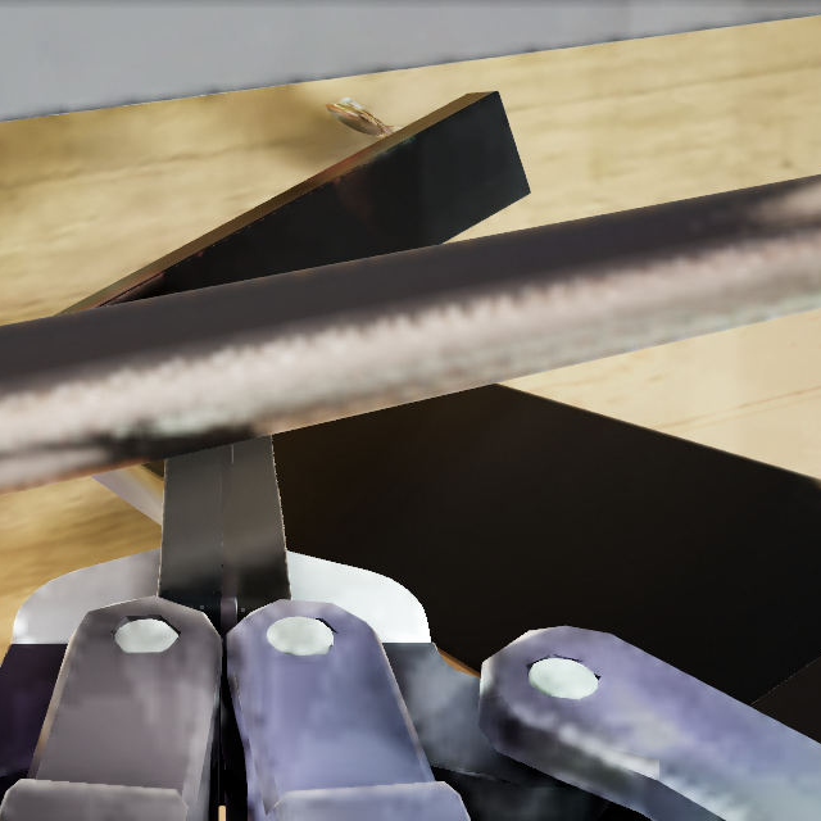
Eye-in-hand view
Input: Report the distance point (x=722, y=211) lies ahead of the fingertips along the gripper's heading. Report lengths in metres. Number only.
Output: 0.019
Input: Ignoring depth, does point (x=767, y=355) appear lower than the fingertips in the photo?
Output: No
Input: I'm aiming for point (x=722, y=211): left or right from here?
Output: right
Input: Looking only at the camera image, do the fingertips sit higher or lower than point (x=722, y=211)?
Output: Lower
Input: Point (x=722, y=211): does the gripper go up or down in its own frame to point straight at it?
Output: up
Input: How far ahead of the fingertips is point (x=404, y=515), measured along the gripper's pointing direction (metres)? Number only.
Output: 0.337
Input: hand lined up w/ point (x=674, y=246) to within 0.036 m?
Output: No
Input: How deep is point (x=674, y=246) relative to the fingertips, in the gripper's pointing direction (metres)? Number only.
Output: 0.012
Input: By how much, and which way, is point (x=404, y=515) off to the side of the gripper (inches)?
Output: right: 2.8
